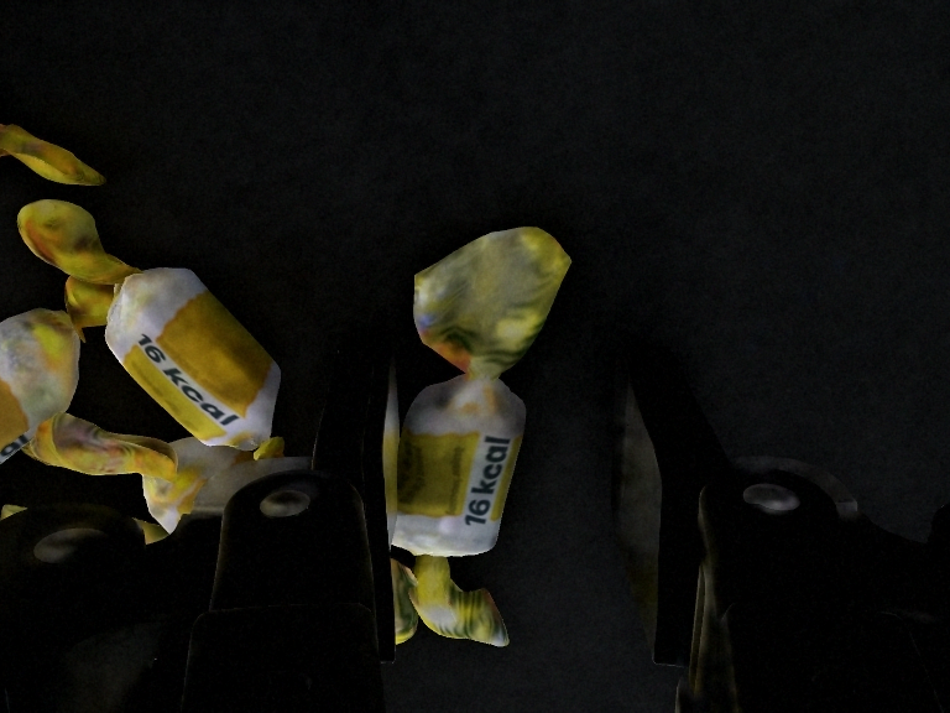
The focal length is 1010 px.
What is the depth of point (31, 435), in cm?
12.8
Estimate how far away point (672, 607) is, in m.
0.102
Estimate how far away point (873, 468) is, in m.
0.147
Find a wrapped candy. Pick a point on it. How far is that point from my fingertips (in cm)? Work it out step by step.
Where the fingertips would meet: pixel (509, 423), depth ≈ 13.6 cm
Wrapped candy: pixel (483, 332), depth ≈ 13.3 cm
Forward = object depth - fingertip depth = 13.3 - 13.6 = -0.3 cm
Right of the fingertips ≈ -0.4 cm
Down from the fingertips ≈ -1.2 cm
Straight-line distance = √(forward² + right² + down²) = √((-0.3)² + (-0.4)² + (-1.2)²) = 1.3 cm
